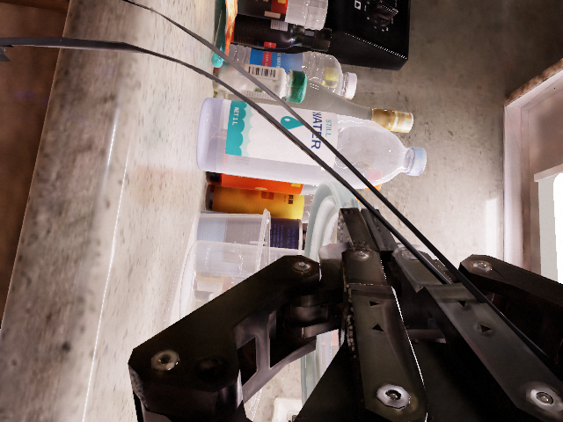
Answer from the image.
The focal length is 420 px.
**Question:** Is the spot at (42, 161) set back farther from the camera than the spot at (452, 23)? True or false?
**Answer:** False.

**Question:** How far is the spot at (39, 385) beyond the spot at (450, 383) as seen from the camera? In millimetres, please.
**Answer:** 73

**Question:** What depth would a depth sensor at the camera report for the spot at (41, 373)? In millimetres, please.
**Answer:** 157

**Question:** Taking 810 mm as the threshold, is the spot at (294, 94) beyond it from the camera? True or false?
**Answer:** False.

**Question:** Could you tell me how far apart the spot at (151, 166) and the spot at (39, 385) really are? In millimetres, please.
**Answer:** 120

